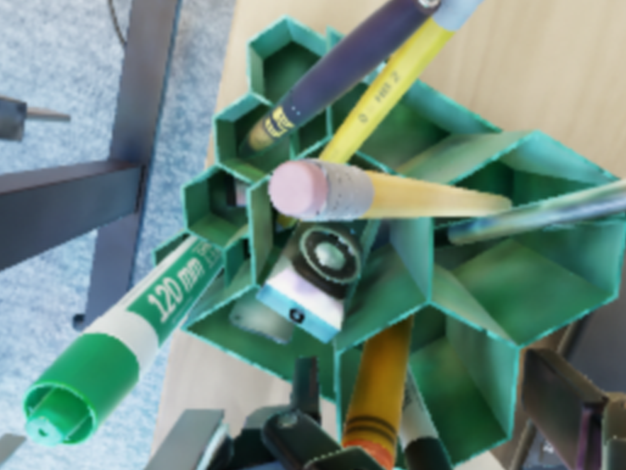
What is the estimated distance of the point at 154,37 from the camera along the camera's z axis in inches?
33.52

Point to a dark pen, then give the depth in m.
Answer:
(376, 28), 0.107 m

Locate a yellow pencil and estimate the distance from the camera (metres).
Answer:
(359, 198), 0.074 metres

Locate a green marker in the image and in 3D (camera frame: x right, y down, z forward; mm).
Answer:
(161, 295), at (-45, 19, 153)

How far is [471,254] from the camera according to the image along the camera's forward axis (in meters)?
0.23

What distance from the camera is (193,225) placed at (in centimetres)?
19.4

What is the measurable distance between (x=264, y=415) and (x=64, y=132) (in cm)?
95.5

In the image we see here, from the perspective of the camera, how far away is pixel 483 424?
0.16m

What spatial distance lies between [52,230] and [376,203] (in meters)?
0.61

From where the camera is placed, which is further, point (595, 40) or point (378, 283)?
point (595, 40)

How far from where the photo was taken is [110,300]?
0.92 m

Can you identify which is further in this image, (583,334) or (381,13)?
(583,334)

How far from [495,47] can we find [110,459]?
113.5 centimetres

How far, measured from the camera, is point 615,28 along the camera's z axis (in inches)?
8.40

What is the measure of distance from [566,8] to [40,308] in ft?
3.42

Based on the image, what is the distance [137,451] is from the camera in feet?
3.49

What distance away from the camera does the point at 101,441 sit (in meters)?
1.06

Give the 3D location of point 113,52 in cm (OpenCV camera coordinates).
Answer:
(-33.7, -29.8, 93.2)

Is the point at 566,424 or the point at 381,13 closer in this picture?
the point at 381,13

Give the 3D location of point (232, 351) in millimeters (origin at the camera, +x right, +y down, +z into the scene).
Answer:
(-27, 41, 172)
